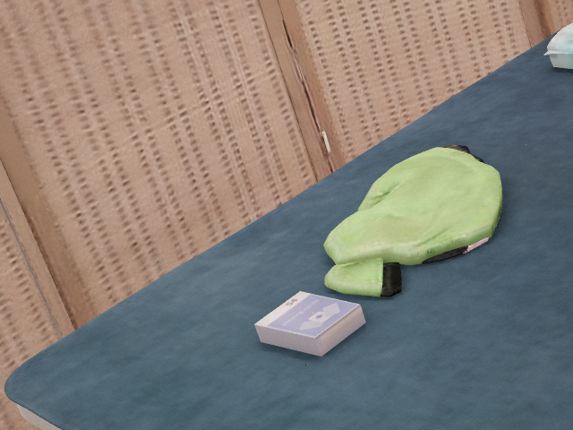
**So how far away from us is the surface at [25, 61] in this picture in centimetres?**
Roughly 160 centimeters

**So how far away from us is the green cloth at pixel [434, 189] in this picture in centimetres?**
Roughly 108 centimeters

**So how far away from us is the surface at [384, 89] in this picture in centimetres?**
Roughly 190 centimeters

